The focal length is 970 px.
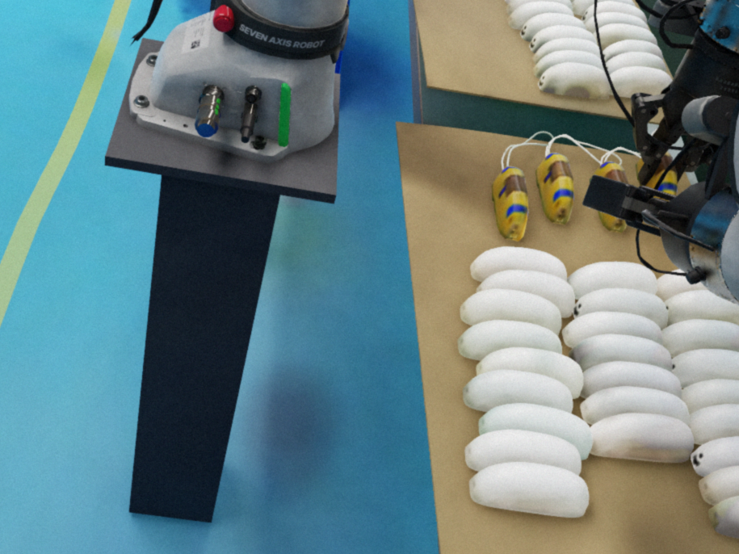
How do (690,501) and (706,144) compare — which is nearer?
(690,501)

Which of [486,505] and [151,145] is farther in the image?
[151,145]

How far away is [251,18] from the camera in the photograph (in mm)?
938

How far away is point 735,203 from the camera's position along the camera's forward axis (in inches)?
26.00

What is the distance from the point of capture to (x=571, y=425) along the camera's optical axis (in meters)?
0.811

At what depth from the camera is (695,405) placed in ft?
2.911

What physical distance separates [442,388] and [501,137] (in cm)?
40.7

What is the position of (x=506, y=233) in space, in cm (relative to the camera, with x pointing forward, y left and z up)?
(101.5, -14.3, 4.5)

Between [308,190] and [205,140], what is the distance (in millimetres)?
122

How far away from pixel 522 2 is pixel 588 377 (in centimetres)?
67.4

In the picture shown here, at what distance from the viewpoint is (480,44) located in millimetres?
1299

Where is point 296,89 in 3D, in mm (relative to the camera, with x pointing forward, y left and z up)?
(976, 74, 190)

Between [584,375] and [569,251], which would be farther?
[569,251]

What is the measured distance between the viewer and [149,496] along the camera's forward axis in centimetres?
147.3

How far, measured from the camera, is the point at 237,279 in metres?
1.147

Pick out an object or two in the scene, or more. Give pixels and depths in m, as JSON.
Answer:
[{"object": "yellow toy", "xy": [549, 174], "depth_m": 1.074}, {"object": "flat brown board", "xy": [465, 35], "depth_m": 1.306}]

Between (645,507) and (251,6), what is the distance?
585 mm

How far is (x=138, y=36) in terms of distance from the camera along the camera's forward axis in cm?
106.2
